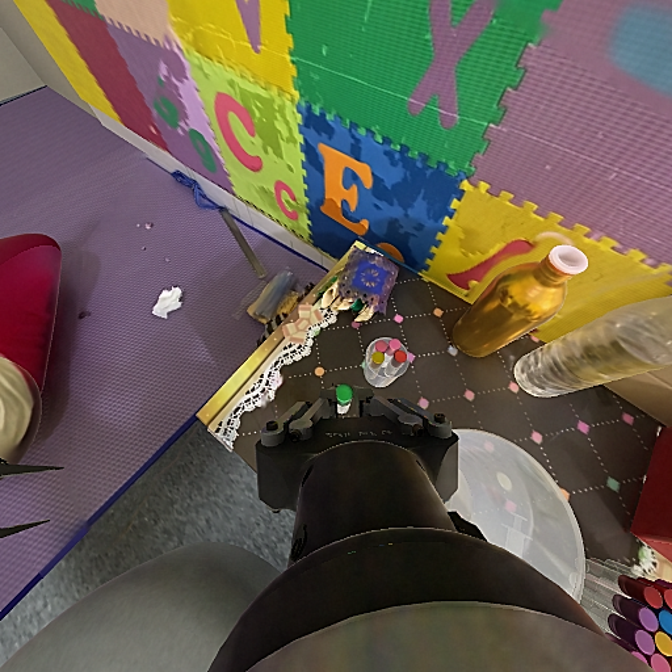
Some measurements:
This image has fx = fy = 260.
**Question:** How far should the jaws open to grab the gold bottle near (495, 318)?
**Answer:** 7.8 cm

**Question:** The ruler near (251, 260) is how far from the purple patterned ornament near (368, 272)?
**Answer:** 50.2 cm

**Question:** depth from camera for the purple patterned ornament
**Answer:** 43.5 cm

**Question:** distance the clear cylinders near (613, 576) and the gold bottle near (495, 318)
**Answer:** 28.5 cm

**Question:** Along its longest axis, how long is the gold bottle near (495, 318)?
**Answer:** 17.3 cm

